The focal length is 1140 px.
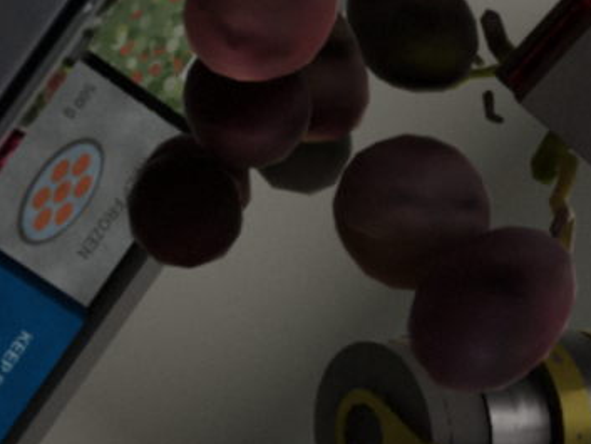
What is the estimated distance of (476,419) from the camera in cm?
44.4

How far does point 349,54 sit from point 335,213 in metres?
0.033

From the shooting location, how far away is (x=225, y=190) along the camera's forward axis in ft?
0.656

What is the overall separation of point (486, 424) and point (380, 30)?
0.258m

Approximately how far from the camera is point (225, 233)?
0.200m

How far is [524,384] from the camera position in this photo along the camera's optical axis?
468 mm

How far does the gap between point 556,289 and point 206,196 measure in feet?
0.197

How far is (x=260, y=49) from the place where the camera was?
0.181m

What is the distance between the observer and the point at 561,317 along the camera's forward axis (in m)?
0.181

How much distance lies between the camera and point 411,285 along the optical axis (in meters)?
0.194

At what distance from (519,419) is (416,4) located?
27.0 centimetres

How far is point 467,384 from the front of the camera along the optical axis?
0.179 metres

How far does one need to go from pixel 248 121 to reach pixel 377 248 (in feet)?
0.102

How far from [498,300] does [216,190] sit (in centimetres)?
5.3

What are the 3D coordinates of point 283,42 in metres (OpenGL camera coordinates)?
(-0.002, 0.028, -0.181)

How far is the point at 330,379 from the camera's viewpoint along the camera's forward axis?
480mm

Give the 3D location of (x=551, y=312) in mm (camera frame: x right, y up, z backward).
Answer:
(40, -14, -179)

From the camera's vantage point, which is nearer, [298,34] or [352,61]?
[298,34]

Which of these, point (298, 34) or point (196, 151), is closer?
point (298, 34)

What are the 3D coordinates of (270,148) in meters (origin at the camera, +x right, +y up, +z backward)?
(-0.004, 0.013, -0.199)
